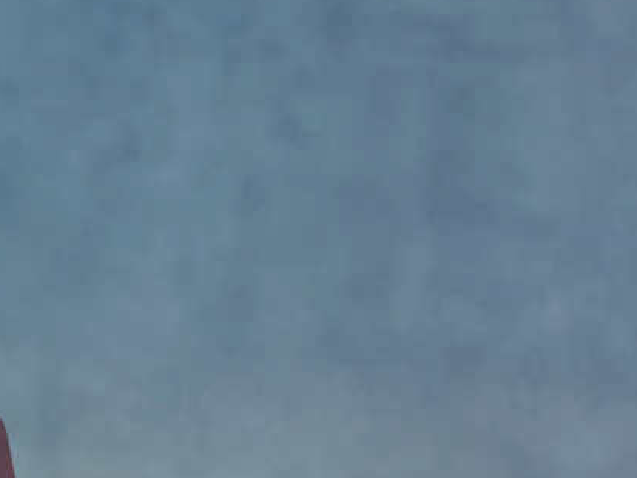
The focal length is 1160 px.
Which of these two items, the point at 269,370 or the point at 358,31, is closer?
the point at 269,370

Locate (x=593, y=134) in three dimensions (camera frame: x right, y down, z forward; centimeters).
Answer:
(5.9, -2.2, 24.8)

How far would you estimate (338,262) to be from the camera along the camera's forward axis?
9.48 inches

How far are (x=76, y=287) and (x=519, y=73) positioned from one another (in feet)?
0.346

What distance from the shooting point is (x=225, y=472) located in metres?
0.228

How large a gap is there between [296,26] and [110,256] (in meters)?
0.066

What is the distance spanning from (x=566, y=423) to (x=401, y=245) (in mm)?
49

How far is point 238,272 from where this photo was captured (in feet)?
0.790

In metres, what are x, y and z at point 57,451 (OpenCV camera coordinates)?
(-0.051, 0.042, 0.230)

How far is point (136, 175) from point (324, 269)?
45 millimetres

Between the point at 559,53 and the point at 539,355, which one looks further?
the point at 559,53

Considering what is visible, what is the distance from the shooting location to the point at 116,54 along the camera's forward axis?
0.258 m

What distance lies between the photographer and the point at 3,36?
0.260m

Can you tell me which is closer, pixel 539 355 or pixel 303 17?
pixel 539 355

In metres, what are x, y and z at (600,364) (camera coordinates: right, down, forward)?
(0.057, 0.025, 0.232)

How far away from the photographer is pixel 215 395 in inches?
9.16

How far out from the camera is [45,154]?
25.1 centimetres

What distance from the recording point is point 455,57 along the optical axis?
10.04 inches

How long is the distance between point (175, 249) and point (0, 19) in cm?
6.8

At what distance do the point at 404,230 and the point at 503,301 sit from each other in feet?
0.083

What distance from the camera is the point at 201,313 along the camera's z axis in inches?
9.38
